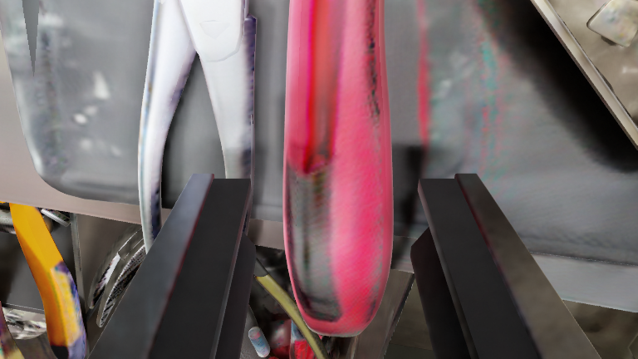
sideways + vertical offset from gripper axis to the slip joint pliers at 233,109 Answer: left by 2.4 cm, up by 1.4 cm
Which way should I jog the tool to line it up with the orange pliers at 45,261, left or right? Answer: left
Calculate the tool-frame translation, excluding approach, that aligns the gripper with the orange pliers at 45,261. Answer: left by 13.7 cm, down by 9.8 cm
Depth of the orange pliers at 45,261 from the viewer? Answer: about 25.1 cm
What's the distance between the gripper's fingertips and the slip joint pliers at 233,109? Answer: about 3.8 cm
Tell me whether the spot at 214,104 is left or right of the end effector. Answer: left
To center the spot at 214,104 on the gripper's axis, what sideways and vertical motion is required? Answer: left by 2.9 cm, up by 1.5 cm
